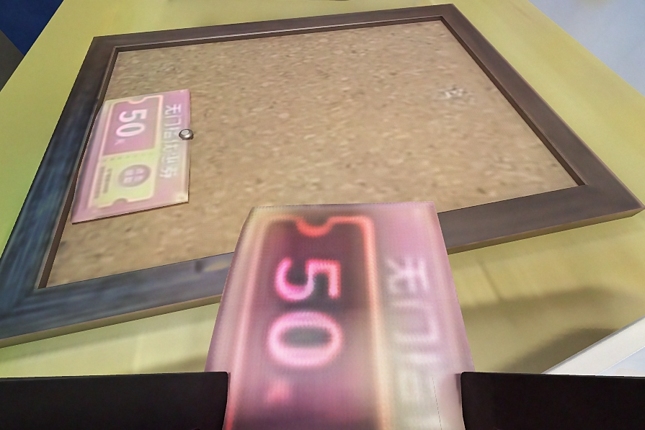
Query: distance camera the pink coupon at pixel (x=117, y=154)
a) 216 millimeters b) 874 millimeters c) 435 millimeters
Result: a)
Query: In 3D, how far are the fingertips from the cork board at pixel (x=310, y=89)?
a) 250 millimeters b) 489 millimeters
Result: a)
Query: how far left-right is the pink coupon at pixel (x=117, y=154) relative to the hand
a) 165 millimeters to the right b) 165 millimeters to the left
Result: b)
